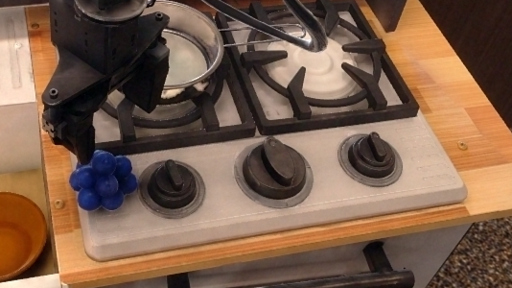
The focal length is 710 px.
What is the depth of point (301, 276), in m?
0.59
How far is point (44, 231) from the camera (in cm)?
56.3
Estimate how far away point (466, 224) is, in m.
0.56
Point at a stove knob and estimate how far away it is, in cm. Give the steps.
Position in the image: (270, 167)
Edges: (247, 154), (302, 187)
Size in the image = sqrt((302 - 247)^2 + (187 - 154)^2) = 64 px
Real size ≈ 4.6 cm
Distance from the camera = focal length * real size / size in the image = 710 * 4.6 / 64 = 51.0 cm
